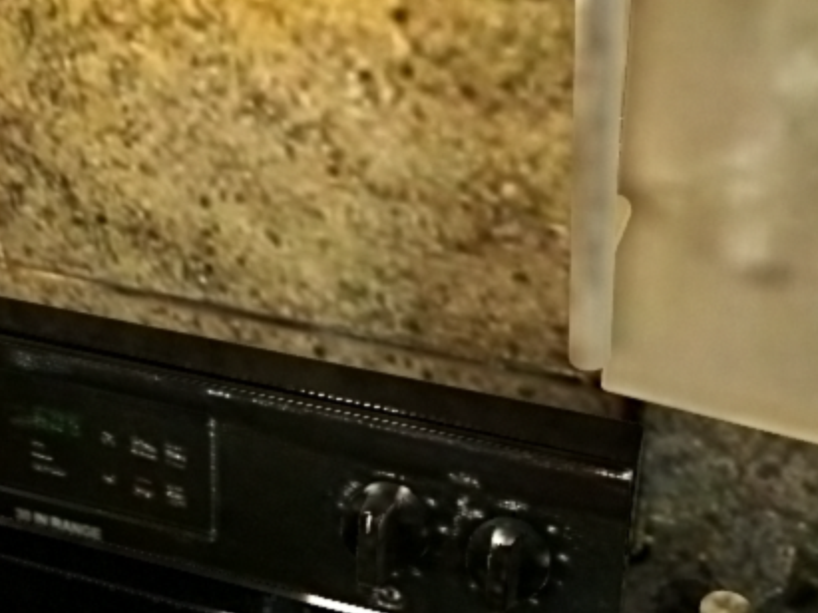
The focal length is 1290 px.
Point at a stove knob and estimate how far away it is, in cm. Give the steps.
Location: (377, 546)
Opposite edges: (371, 483), (401, 571)
Span in pixels = √((401 - 371)² + (571 - 483)²) = 93 px
True span ≈ 5.8 cm
Distance = focal length × true span / span in pixels = 1290 × 5.8 / 93 = 80.5 cm
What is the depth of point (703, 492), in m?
0.805
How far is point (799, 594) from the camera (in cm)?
82.1
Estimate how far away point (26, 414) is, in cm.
84.1
